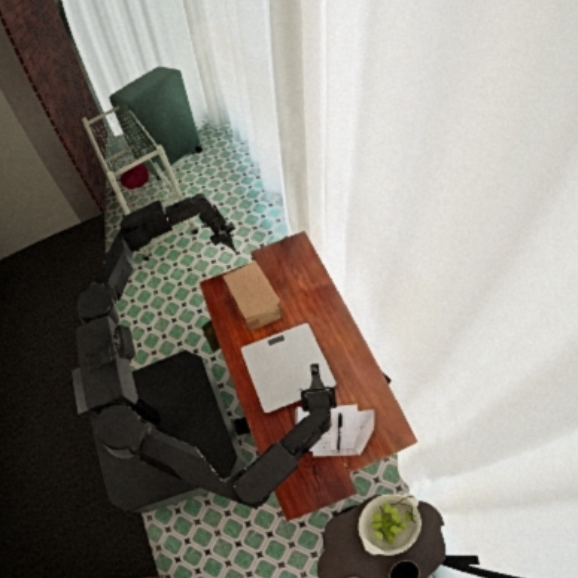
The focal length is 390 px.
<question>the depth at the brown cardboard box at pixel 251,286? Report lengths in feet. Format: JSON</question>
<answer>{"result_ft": 4.6}</answer>
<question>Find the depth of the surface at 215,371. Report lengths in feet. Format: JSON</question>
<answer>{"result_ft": 6.2}</answer>
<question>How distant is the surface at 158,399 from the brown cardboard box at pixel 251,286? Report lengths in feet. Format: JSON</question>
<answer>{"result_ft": 2.2}</answer>
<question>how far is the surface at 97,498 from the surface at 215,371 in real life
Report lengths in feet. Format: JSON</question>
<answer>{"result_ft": 3.0}</answer>
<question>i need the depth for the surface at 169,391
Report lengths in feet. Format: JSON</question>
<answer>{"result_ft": 5.2}</answer>
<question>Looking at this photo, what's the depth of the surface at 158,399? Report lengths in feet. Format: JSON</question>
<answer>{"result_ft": 5.1}</answer>
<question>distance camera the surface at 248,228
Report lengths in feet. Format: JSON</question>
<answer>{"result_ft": 7.8}</answer>
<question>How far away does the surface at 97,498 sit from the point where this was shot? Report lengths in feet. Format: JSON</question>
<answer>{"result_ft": 5.0}</answer>
